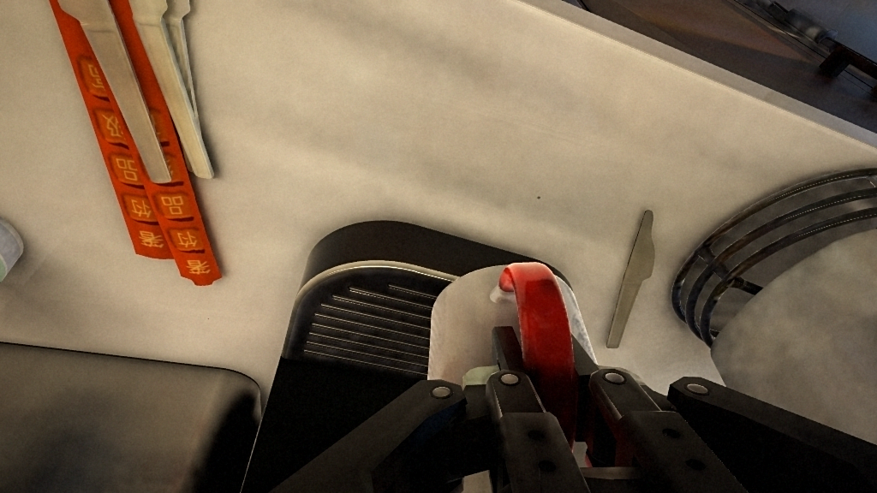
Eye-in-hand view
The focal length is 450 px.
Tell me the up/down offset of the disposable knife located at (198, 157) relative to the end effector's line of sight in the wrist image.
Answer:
up: 7.0 cm
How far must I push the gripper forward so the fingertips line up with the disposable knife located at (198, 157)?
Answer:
9.6 cm
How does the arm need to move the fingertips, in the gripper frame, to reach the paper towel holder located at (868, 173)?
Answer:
right: 21.0 cm, up: 6.0 cm, forward: 10.4 cm
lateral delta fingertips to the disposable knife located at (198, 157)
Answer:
left: 16.2 cm
